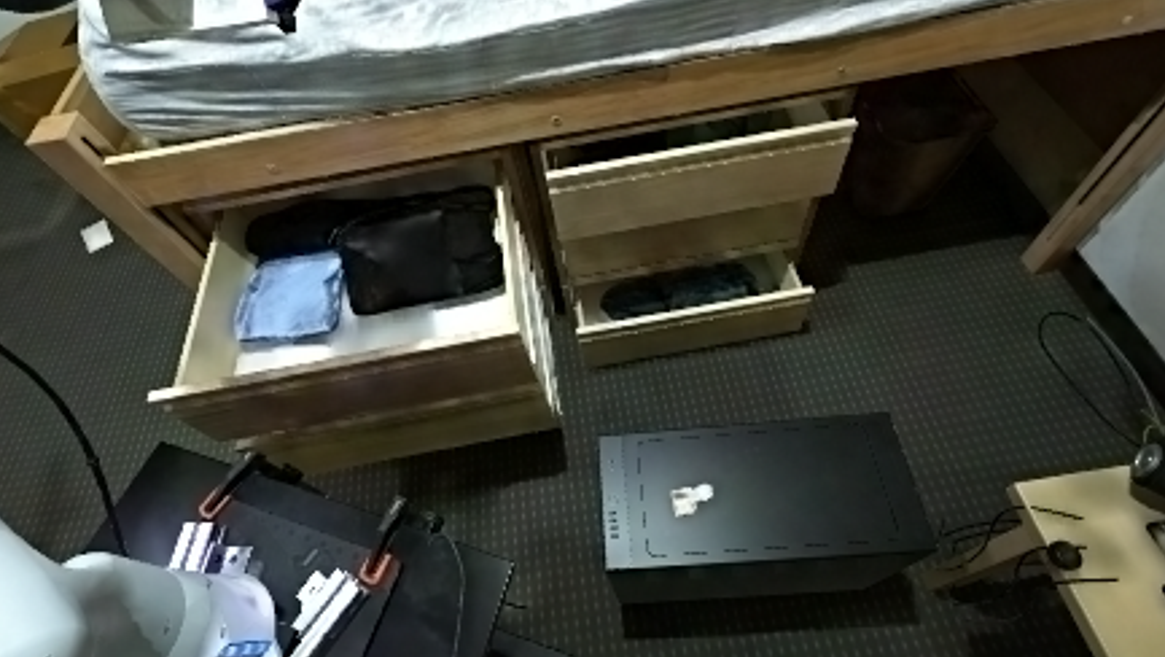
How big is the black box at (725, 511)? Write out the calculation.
Physical span ≈ 53.8 cm
Edges: (602, 522), (919, 496)
Span in pixels = √((919 - 602)² + (522 - 496)²) = 318 px
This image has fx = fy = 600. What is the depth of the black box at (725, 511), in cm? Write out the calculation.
Depth = focal length × physical span / span in pixels = 600 × 53.8 / 318 = 101.5 cm
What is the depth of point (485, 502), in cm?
153.9
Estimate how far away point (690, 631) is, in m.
1.329
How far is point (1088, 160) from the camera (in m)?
1.593
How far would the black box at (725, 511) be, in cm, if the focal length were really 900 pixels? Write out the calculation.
Depth = focal length × physical span / span in pixels = 900 × 53.8 / 318 = 152.3 cm
